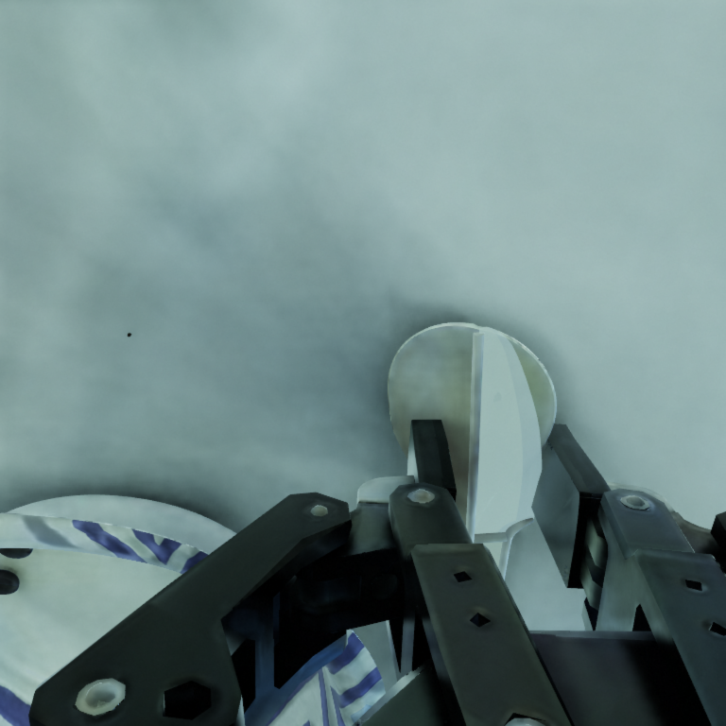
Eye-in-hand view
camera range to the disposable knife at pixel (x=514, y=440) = 15.2cm
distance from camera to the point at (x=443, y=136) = 13.3cm
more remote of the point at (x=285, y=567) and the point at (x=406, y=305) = the point at (x=406, y=305)
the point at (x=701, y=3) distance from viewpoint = 12.0cm
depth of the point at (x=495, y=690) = 7.4cm
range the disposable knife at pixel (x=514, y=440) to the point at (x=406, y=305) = 3.9cm
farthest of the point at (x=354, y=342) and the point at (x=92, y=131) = the point at (x=354, y=342)
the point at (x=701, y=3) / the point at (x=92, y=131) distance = 11.5cm
